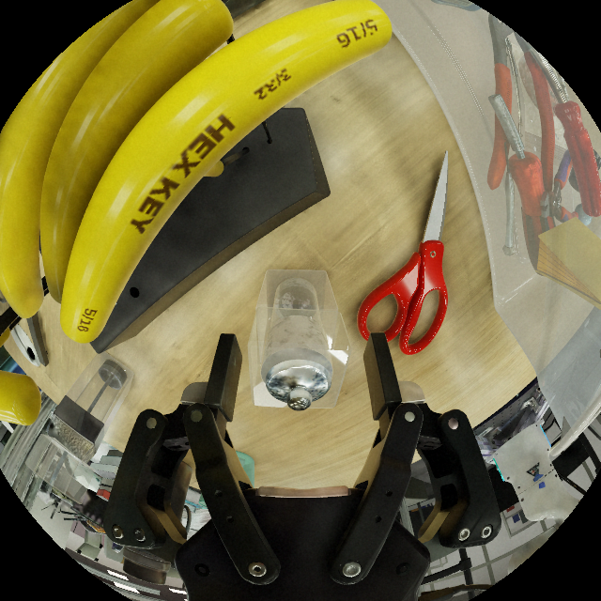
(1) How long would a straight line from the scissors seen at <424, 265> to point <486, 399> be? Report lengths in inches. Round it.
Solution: 11 in
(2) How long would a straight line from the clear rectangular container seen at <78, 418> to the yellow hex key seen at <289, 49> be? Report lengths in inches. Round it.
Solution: 10 in
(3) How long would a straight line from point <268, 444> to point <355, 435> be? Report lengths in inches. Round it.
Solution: 4 in
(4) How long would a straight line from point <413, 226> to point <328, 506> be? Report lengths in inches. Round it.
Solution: 6 in
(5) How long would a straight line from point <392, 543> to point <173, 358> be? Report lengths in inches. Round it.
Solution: 8 in
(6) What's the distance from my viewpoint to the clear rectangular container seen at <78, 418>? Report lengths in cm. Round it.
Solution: 12 cm
